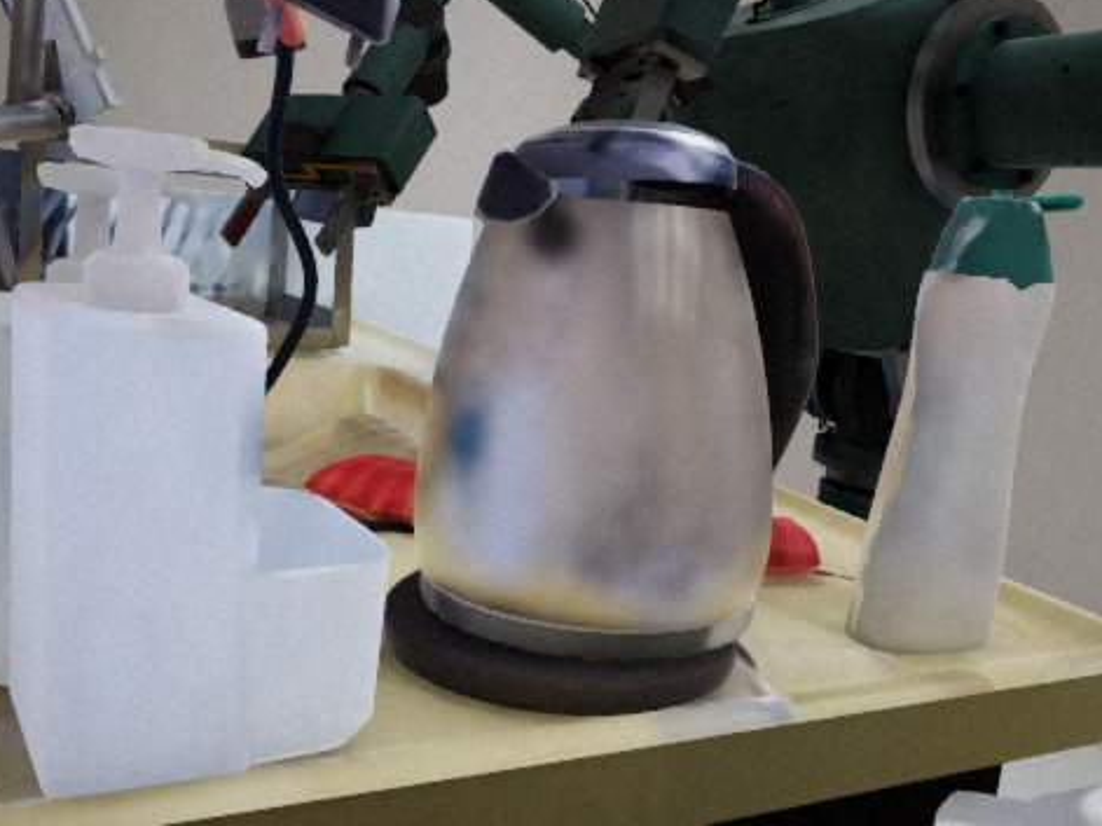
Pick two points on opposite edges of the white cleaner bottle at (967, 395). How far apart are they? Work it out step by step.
Real size ≈ 20.8 cm
Opposite edges: (912, 654), (1010, 196)
Size in the image = √((1010 − 912)² + (654 − 196)²) = 468 px
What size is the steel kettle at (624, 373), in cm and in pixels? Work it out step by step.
Real size ≈ 20.5 cm
Opposite edges: (554, 654), (686, 126)
Size in the image = √((686 − 554)² + (654 − 126)²) = 544 px
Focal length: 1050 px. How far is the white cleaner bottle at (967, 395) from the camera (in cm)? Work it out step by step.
Distance from the camera = focal length × real size / size in the image = 1050 × 20.8 / 468 = 46.7 cm
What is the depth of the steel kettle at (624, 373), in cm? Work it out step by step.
Distance from the camera = focal length × real size / size in the image = 1050 × 20.5 / 544 = 39.6 cm
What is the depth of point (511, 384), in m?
0.40
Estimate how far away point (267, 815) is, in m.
0.29
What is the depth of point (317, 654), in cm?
31.7
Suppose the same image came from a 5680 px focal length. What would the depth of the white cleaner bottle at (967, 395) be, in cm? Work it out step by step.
Distance from the camera = focal length × real size / size in the image = 5680 × 20.8 / 468 = 252.4 cm
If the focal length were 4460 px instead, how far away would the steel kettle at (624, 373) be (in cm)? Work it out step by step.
Distance from the camera = focal length × real size / size in the image = 4460 × 20.5 / 544 = 168.1 cm
